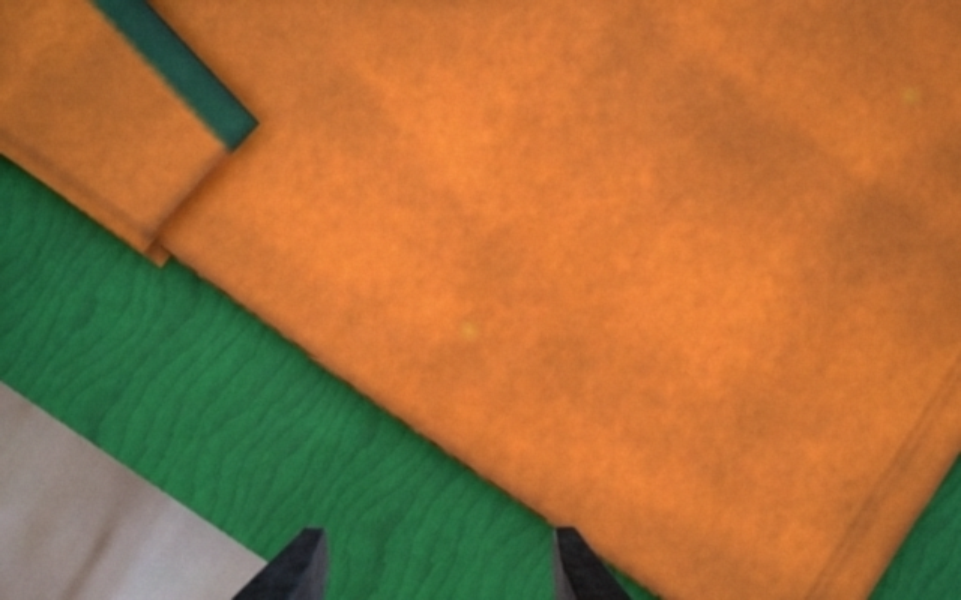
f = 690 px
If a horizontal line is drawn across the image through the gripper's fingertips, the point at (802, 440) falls above it.
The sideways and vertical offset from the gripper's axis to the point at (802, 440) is 123 millimetres right and 38 millimetres down.
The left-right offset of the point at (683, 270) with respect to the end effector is 81 millimetres right.
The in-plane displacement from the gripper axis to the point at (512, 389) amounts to 19 millimetres right and 20 millimetres down.
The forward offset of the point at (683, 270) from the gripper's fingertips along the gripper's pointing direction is 120 millimetres.
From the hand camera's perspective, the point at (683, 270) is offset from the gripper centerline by 17 millimetres up.
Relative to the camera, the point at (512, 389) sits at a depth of 241 millimetres.
